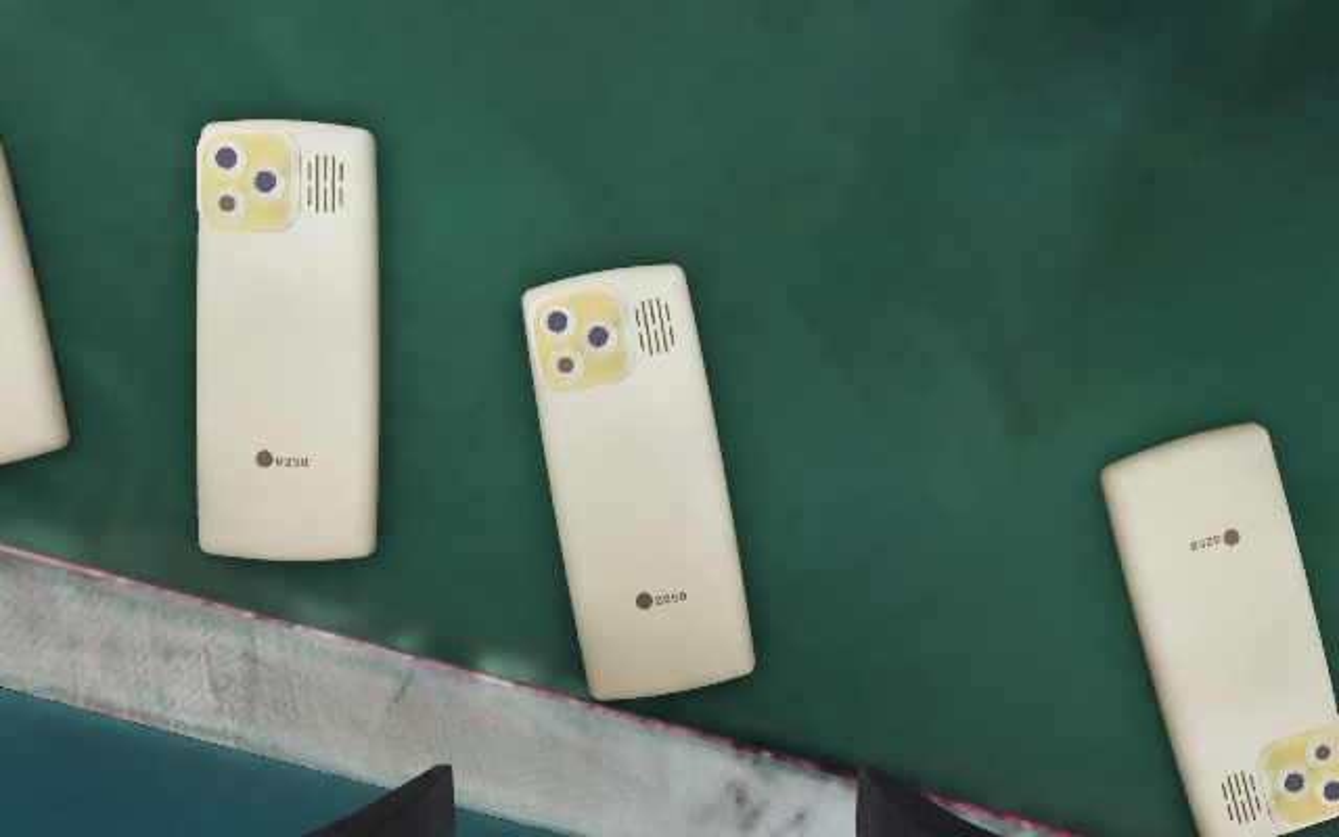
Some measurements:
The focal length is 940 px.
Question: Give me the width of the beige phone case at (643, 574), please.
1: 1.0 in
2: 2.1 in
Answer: 2: 2.1 in

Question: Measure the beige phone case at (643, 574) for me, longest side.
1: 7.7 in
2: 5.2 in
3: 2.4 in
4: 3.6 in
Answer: 2: 5.2 in

